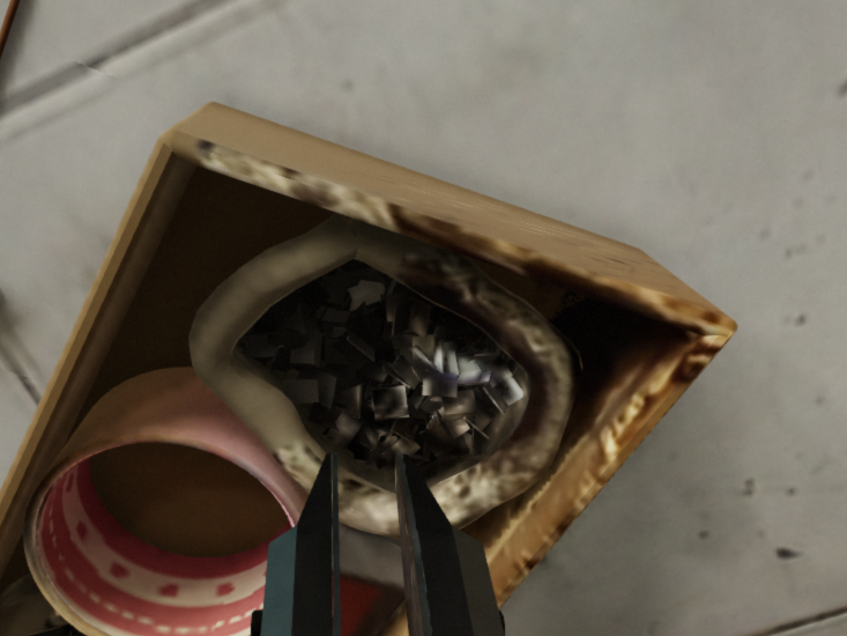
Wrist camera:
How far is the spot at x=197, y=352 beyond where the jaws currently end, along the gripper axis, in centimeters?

4.0 centimeters

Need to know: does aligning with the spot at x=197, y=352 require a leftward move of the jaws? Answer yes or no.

yes

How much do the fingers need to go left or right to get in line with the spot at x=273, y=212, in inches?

left by 1.0 inches

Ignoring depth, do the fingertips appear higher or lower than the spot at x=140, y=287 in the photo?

lower

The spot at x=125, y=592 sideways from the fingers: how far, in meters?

left by 0.077 meters

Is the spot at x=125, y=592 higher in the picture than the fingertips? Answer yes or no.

no

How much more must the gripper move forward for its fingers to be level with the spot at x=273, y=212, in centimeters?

8.7 centimeters

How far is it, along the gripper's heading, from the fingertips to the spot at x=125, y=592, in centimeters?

4.4 centimeters

